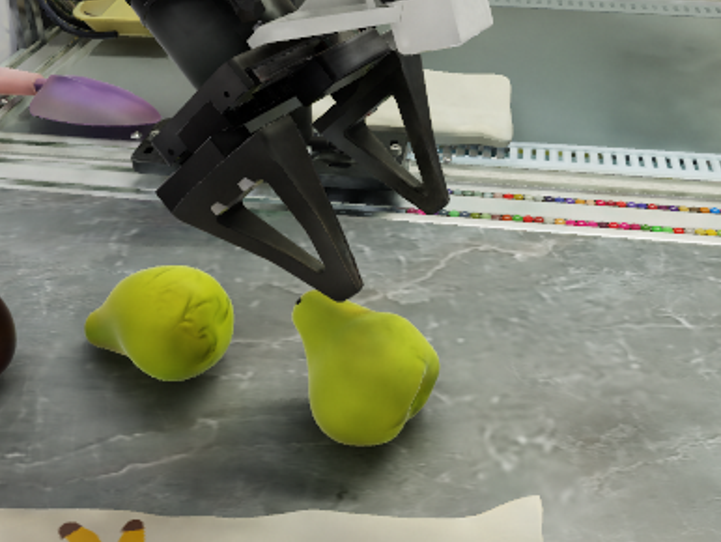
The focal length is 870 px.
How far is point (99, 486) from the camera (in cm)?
42.1
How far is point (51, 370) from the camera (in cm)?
48.6
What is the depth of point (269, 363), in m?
0.496
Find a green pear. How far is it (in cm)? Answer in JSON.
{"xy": [381, 391], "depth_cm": 41.5}
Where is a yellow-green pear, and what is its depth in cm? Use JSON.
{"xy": [169, 313], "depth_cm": 44.9}
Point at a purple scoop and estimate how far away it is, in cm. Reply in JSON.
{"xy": [99, 98], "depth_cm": 73.7}
